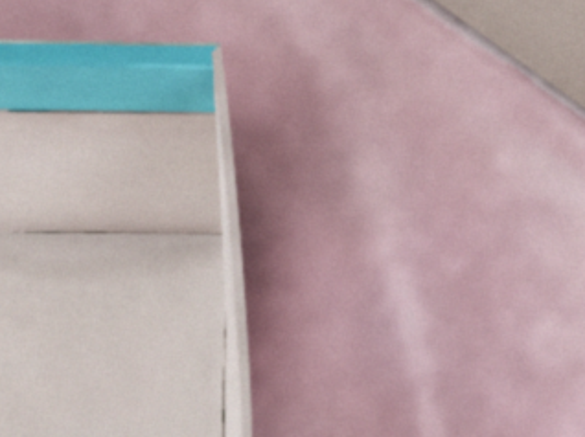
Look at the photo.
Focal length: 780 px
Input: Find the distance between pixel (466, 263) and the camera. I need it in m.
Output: 0.260 m
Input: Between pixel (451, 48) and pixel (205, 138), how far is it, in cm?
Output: 12.6 cm
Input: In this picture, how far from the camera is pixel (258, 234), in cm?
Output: 25.9 cm
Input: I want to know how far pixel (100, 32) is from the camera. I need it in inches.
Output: 10.2 in
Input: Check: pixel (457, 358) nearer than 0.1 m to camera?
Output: No
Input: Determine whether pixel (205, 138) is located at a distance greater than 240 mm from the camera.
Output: No
